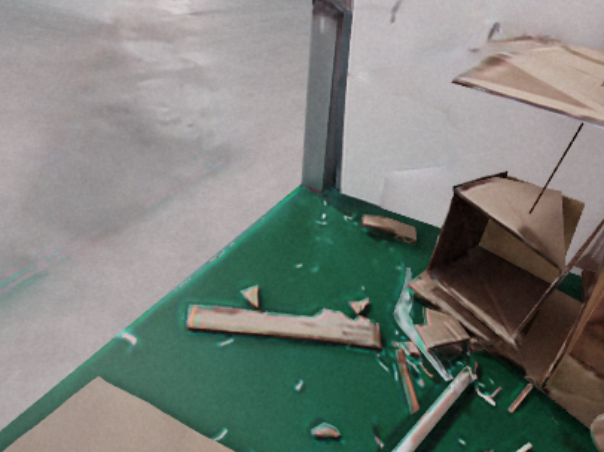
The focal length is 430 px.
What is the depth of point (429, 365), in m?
0.410
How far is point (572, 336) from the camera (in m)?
0.334
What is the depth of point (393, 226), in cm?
57.7
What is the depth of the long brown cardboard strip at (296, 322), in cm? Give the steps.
Physical size ≈ 18.8 cm
Edges: (187, 311), (379, 332)
Apparent size = √((379 - 187)² + (332 - 311)²) = 193 px
Depth = focal length × physical size / apparent size = 430 × 18.8 / 193 = 41.9 cm
